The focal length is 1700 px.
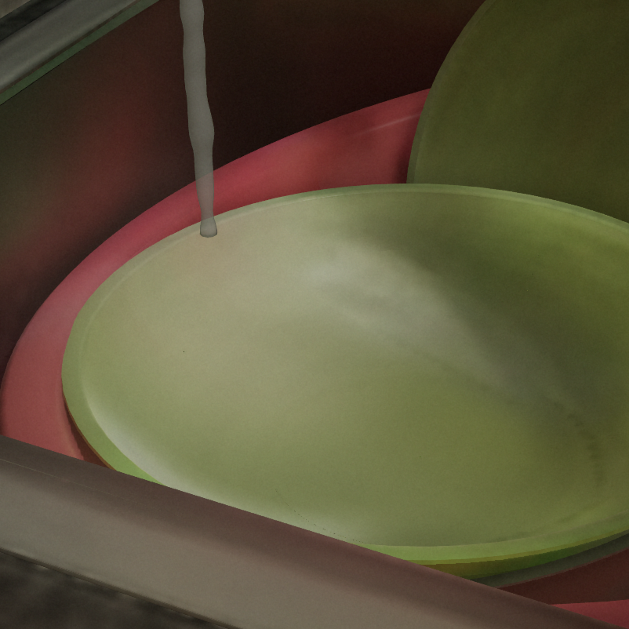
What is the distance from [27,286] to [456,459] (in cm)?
14.8

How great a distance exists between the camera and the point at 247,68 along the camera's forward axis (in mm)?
657

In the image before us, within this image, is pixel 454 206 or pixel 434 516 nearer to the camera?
pixel 434 516

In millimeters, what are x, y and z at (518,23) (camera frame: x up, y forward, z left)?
(105, 616, -73)

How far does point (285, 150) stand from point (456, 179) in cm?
6.5

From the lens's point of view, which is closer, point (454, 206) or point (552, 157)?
point (454, 206)

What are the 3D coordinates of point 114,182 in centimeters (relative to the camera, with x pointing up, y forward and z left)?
(4.5, 58.5, 6.9)

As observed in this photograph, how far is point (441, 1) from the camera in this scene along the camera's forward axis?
673 millimetres

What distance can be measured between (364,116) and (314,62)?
0.06m

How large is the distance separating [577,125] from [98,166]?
0.18m

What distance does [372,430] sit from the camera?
1.788 ft

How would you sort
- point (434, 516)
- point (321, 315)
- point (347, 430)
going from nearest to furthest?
point (434, 516) → point (347, 430) → point (321, 315)

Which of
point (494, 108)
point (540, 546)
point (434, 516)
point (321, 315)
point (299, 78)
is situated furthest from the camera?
point (299, 78)

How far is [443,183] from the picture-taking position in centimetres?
62.6

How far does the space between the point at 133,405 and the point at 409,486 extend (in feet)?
0.29

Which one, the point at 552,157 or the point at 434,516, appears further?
the point at 552,157

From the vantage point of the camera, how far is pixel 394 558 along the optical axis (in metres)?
0.33

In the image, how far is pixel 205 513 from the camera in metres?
0.34

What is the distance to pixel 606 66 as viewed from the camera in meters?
0.62

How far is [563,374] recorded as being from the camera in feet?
1.84

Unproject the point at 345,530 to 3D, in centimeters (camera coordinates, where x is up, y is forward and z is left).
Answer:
(-6.3, 49.9, -0.9)

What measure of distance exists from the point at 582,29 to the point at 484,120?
48 millimetres

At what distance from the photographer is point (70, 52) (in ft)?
1.81
